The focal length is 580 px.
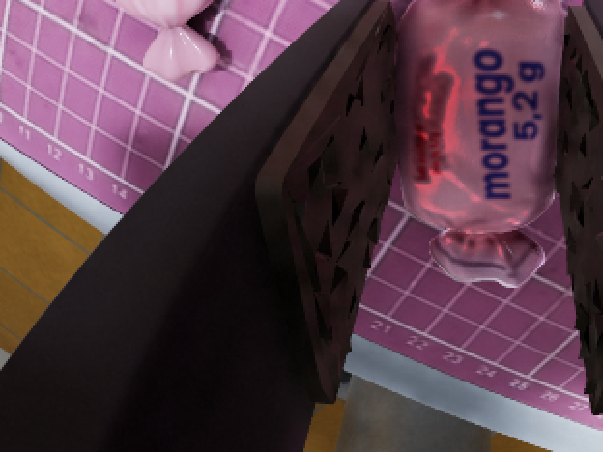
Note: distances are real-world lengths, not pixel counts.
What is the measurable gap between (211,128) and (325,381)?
0.076 feet

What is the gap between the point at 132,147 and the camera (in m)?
0.127

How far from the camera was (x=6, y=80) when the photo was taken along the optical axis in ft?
0.419

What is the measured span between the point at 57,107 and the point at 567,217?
0.372ft

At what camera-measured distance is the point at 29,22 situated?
116 millimetres

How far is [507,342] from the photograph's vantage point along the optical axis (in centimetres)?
13.1

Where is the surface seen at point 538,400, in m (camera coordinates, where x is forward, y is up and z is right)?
(0.143, -0.049, 0.062)

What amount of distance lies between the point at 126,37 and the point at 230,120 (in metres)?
0.078

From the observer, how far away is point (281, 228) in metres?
0.040

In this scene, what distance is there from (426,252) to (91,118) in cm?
8.0

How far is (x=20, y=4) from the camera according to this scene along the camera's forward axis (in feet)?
0.373

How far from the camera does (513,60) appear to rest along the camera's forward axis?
6.2cm

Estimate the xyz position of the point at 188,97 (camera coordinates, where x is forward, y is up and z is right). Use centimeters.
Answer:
(11.5, 2.5, -2.4)

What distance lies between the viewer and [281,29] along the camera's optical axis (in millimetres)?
100

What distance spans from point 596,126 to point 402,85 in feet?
0.094

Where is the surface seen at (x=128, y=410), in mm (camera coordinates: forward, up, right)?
(25, -8, -8)

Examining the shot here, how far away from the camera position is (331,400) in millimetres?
51
